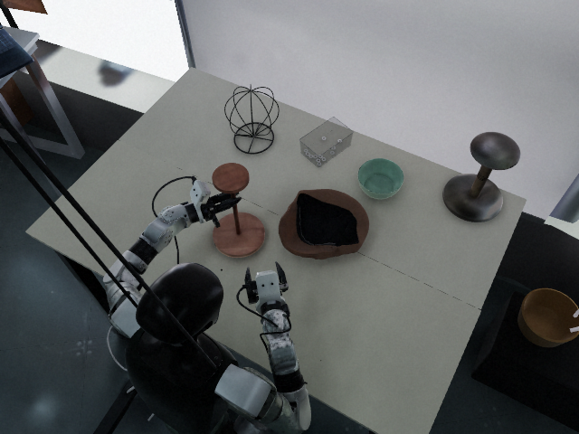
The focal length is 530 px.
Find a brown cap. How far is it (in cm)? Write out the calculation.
Position in the image: (316, 219)
Edge pixels: (278, 224), (368, 224)
Span in pixels = 368 - 278 = 90 px
Actual span ≈ 24.1 cm
Distance = focal length * actual span / span in pixels = 530 * 24.1 / 90 = 141.9 cm
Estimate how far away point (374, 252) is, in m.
1.443
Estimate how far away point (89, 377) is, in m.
2.058
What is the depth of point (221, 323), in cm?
134.0
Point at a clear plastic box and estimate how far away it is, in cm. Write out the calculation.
Position in the image: (329, 151)
Edge pixels: (305, 156), (347, 126)
Span in pixels = sqrt((347 - 305)^2 + (156 - 126)^2) = 52 px
Actual span ≈ 15.9 cm
Distance = focal length * actual span / span in pixels = 530 * 15.9 / 52 = 162.1 cm
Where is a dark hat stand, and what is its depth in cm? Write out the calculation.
Position in the image: (463, 192)
Edge pixels: (464, 220), (497, 132)
Span in pixels = sqrt((497 - 464)^2 + (220 - 132)^2) = 94 px
Actual span ≈ 26.0 cm
Distance = focal length * actual span / span in pixels = 530 * 26.0 / 94 = 146.6 cm
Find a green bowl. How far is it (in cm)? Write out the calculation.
Position in the image: (371, 179)
Edge pixels: (358, 179), (403, 179)
Span in pixels = 403 - 358 = 45 px
Actual span ≈ 12.9 cm
Distance = focal length * actual span / span in pixels = 530 * 12.9 / 45 = 151.9 cm
